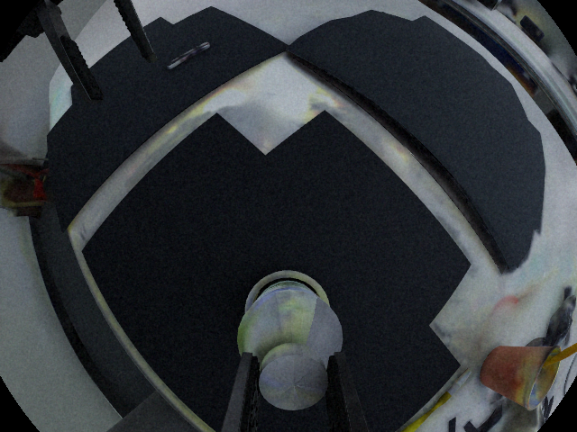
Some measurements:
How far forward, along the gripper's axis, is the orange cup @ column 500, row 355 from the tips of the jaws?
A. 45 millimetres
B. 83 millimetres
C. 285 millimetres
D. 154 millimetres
B
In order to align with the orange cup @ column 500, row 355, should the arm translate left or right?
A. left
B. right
B
